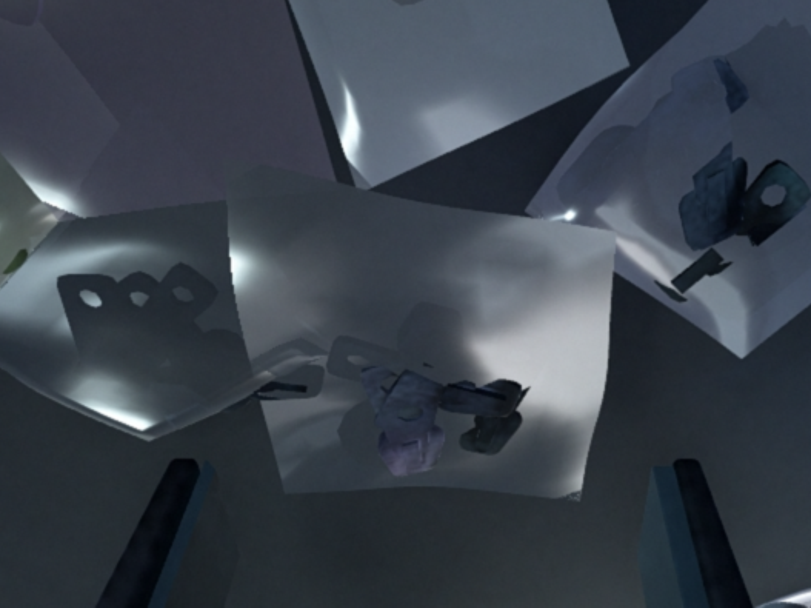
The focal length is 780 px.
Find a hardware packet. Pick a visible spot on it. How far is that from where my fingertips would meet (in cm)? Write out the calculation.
Where the fingertips would meet: at (437, 511), depth ≈ 11.8 cm
Hardware packet: at (403, 305), depth ≈ 10.4 cm
Ahead = object depth - fingertip depth = 10.4 - 11.8 = -1.4 cm
Right of the fingertips ≈ -0.3 cm
Down from the fingertips ≈ -3.2 cm
Straight-line distance = √(ahead² + right² + down²) = √((-1.4)² + (-0.3)² + (-3.2)²) = 3.5 cm
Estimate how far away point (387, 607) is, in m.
0.152
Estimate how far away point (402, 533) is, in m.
0.142
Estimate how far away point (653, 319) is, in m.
0.120
